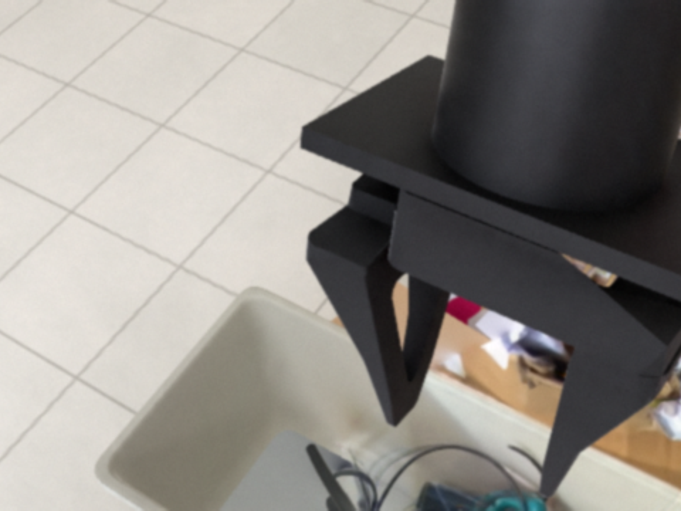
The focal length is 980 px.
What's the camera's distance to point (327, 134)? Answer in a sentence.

Measured from the camera, point (327, 134) is 23.6 cm away.

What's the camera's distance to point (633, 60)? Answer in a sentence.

Measured from the camera, point (633, 60) is 19.9 cm away.

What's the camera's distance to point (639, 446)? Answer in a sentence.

Measured from the camera, point (639, 446) is 126.6 cm away.

